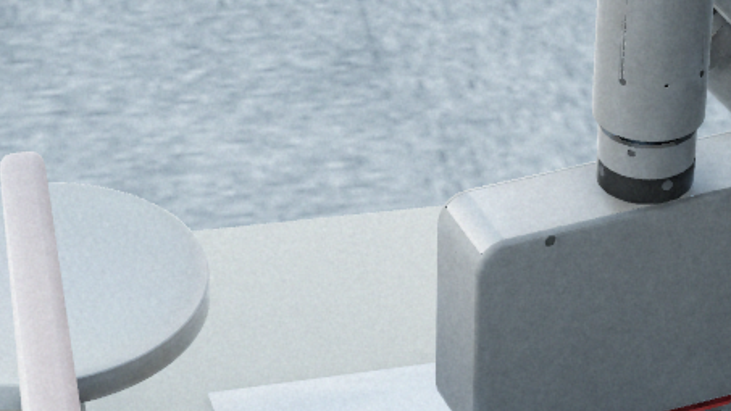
Measured from the camera, the point at (x=625, y=298) is 1.27 m away.
Between the point at (x=362, y=257) and the point at (x=612, y=150), the object deeper in the scene is the point at (x=362, y=257).
The Euclidean distance from the point at (x=488, y=344) to the point at (x=625, y=298) measures 0.06 m.
